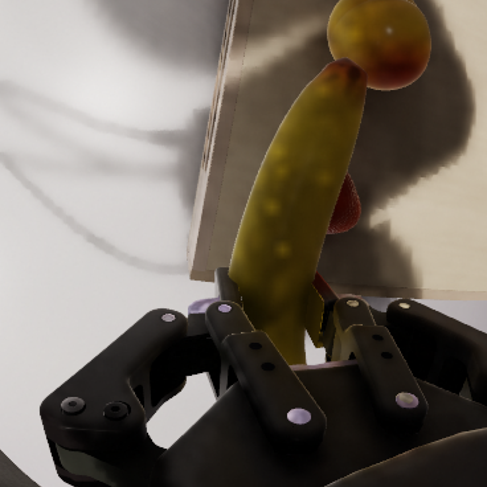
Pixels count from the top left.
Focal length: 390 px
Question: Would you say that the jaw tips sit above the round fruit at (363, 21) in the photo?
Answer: no

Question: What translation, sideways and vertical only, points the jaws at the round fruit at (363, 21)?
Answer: 52 mm to the right / 124 mm up

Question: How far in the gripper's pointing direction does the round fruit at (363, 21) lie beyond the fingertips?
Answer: approx. 19 mm

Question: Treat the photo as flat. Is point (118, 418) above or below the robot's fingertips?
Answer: below

